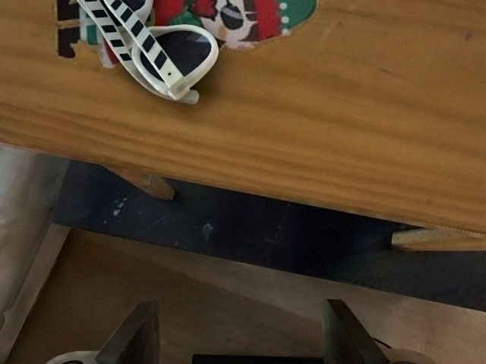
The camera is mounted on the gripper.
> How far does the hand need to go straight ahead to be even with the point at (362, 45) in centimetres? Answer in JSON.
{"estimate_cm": 9}
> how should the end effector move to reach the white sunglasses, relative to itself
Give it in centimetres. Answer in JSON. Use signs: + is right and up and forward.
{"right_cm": -4, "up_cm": 12, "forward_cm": 5}
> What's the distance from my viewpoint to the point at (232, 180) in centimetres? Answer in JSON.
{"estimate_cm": 18}
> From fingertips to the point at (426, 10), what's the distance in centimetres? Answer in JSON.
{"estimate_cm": 22}
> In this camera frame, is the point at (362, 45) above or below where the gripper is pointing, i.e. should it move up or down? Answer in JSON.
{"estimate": "up"}
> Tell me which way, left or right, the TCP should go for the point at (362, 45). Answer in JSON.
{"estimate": "right"}
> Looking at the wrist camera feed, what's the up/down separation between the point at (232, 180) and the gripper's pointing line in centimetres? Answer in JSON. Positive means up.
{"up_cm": 5}
